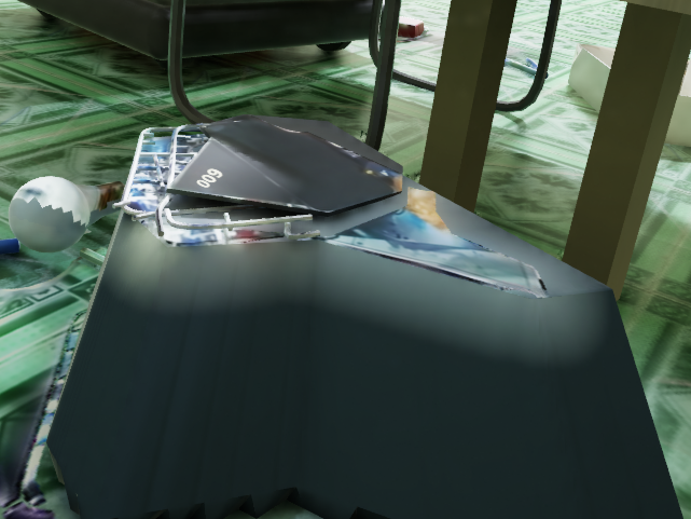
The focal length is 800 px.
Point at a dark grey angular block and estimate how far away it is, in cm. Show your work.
Location: (463, 448)
Edge pixels: (76, 343), (643, 390)
Apparent size = √((643 - 76)² + (390 - 343)²) = 569 px
Actual size ≈ 30.3 cm
Distance = focal length × actual size / apparent size = 800 × 30.3 / 569 = 42.6 cm
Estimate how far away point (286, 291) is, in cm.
44.4
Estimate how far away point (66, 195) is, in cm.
58.7
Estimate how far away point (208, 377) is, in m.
0.410
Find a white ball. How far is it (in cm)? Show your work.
Location: (65, 204)
Edge pixels: (8, 211), (100, 218)
Apparent size = √((100 - 8)² + (218 - 211)²) = 92 px
Actual size ≈ 6.8 cm
Distance = focal length × actual size / apparent size = 800 × 6.8 / 92 = 59.1 cm
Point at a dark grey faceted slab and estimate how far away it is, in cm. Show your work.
Location: (311, 159)
Edge pixels: (199, 149), (401, 180)
Apparent size = √((401 - 199)² + (180 - 149)²) = 204 px
Actual size ≈ 14.3 cm
Distance = focal length × actual size / apparent size = 800 × 14.3 / 204 = 56.1 cm
